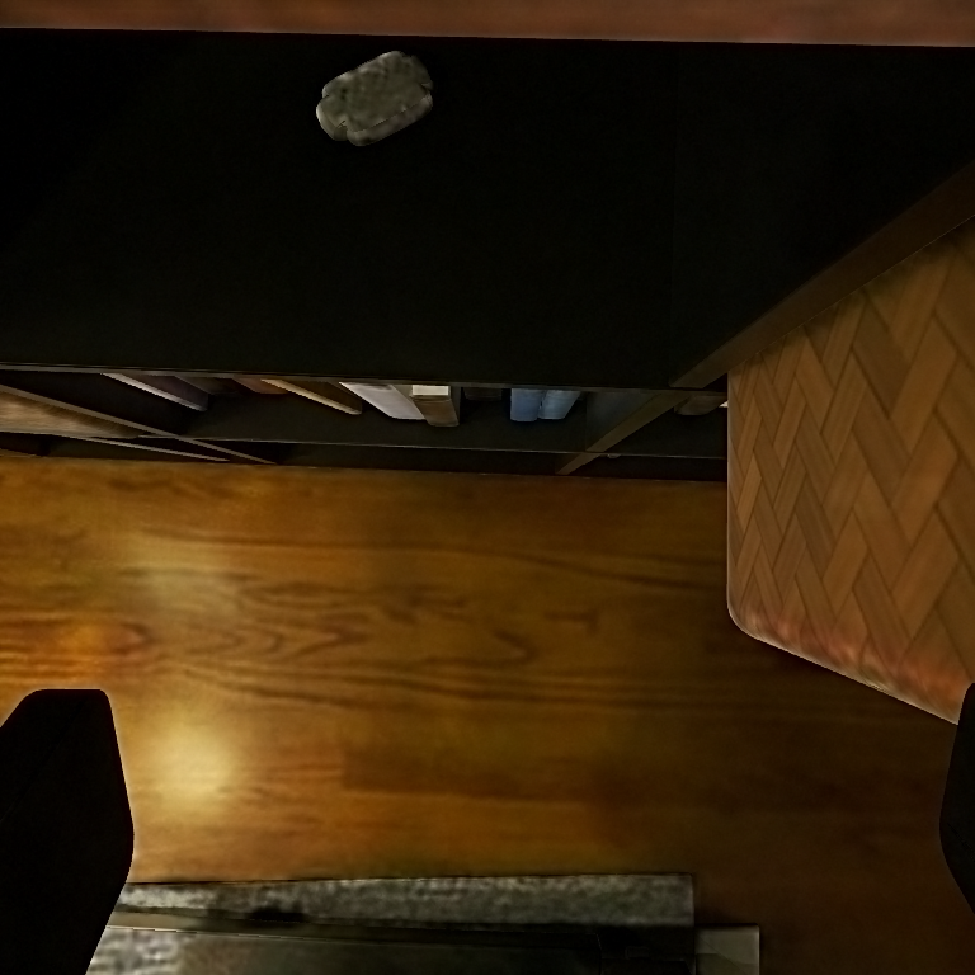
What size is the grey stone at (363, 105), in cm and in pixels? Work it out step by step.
Actual span ~ 5.4 cm
Opposite edges: (321, 126), (432, 72)
Span in pixels = sqrt((432 - 321)**2 + (126 - 72)**2) = 123 px
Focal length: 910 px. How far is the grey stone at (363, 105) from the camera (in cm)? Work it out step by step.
Depth = focal length * actual span / span in pixels = 910 * 5.4 / 123 = 40.0 cm
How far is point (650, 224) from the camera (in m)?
0.406
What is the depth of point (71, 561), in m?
1.140
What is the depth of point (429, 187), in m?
0.406
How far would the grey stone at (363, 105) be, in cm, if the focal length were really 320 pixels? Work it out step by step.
Depth = focal length * actual span / span in pixels = 320 * 5.4 / 123 = 14.0 cm
